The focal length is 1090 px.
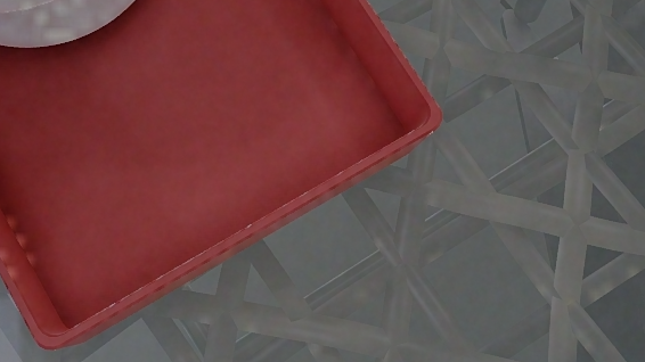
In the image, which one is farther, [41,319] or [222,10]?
[222,10]

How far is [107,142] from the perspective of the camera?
267 millimetres

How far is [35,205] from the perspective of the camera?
0.862 ft

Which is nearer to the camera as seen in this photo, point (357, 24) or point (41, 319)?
point (41, 319)

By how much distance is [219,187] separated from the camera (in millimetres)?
265

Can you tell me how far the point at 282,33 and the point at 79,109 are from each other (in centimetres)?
5.4

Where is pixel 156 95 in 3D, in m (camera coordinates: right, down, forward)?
(-0.041, -0.021, 0.271)

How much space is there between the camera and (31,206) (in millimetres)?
263

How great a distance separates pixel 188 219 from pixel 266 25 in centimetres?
5.4

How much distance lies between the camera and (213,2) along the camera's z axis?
278mm

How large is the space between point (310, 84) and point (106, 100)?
5.1cm

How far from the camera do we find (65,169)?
0.871ft

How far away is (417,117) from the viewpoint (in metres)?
0.258

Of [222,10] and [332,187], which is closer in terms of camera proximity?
[332,187]

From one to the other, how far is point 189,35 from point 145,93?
0.062 ft

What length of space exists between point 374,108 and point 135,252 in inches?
2.69

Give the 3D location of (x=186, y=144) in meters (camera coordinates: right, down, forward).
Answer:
(-0.033, -0.009, 0.268)

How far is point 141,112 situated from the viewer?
0.885 ft

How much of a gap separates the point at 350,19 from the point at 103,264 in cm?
8.4

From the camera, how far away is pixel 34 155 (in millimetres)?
266

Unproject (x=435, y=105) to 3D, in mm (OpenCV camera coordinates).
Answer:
(26, -17, 251)
